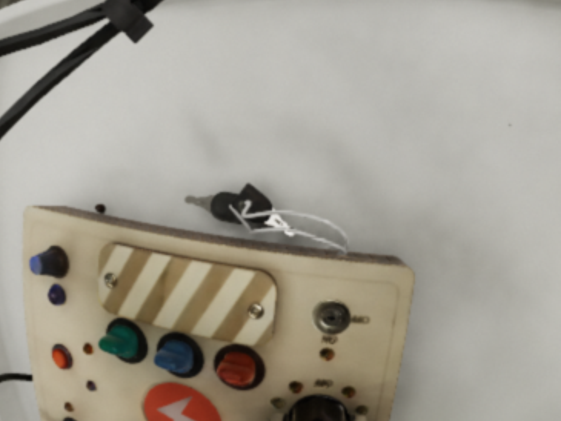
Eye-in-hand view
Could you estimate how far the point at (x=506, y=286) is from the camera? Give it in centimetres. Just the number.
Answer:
16.5
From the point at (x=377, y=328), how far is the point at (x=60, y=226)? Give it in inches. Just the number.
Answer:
6.1
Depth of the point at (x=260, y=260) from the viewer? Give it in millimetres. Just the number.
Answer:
148
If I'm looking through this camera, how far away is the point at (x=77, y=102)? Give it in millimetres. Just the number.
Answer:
188
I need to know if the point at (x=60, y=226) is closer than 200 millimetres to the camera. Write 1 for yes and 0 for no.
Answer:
1
